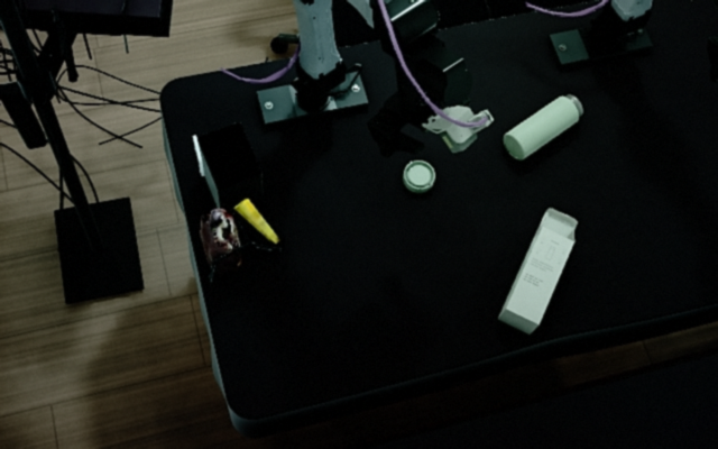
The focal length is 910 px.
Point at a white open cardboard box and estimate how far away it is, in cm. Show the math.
Pixel: (536, 286)
Edge pixels: (523, 263), (558, 279)
Apparent size = √((558 − 523)² + (279 − 263)²) = 38 px
Real size ≈ 6.9 cm
Depth = focal length × real size / apparent size = 910 × 6.9 / 38 = 165.2 cm
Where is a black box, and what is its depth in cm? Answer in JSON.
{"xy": [220, 154], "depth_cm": 159.3}
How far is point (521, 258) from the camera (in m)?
1.72
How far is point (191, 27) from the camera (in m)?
2.72
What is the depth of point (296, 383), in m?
1.59
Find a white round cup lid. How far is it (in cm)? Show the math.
Pixel: (424, 177)
Edge pixels: (403, 176), (435, 176)
Apparent size = 435 − 403 = 32 px
Real size ≈ 6.2 cm
Depth = focal length × real size / apparent size = 910 × 6.2 / 32 = 176.3 cm
